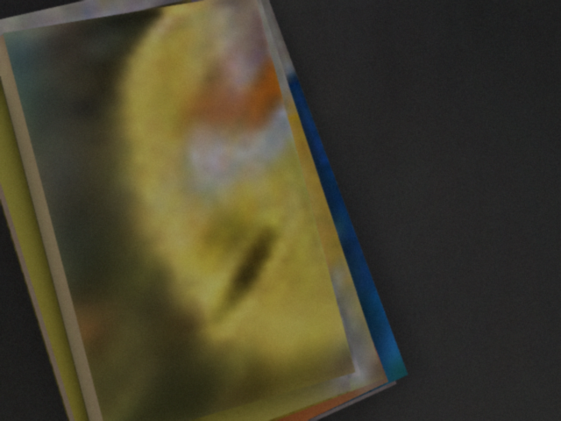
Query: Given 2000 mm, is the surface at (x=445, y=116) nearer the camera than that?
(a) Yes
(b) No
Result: a
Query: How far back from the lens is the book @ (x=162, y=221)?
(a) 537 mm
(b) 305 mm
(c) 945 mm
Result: c
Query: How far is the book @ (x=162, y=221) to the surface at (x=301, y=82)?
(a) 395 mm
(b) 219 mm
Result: b
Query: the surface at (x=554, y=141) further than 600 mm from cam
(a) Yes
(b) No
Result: a
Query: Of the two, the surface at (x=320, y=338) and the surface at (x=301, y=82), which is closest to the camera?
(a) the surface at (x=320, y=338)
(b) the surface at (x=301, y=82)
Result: a
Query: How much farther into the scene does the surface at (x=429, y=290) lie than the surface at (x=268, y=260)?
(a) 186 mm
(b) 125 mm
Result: a
